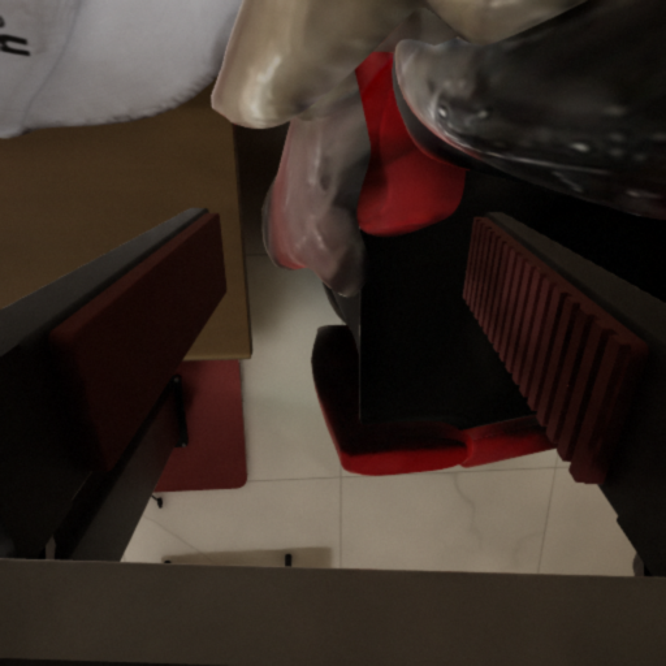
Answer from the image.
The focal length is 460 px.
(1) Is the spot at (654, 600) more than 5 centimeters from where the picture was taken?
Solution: No
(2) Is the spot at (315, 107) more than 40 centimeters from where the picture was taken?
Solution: No
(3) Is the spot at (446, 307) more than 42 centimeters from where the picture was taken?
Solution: No
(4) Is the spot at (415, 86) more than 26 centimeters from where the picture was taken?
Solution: No
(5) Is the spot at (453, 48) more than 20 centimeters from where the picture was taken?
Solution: No
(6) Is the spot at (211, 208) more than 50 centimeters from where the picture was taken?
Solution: No
